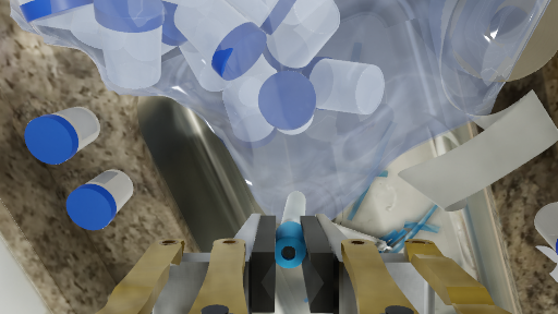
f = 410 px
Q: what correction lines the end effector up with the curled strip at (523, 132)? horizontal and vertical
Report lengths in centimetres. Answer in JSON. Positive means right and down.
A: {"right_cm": 20.6, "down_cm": -5.4}
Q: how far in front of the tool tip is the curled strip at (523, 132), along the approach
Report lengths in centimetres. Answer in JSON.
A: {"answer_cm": 15.4}
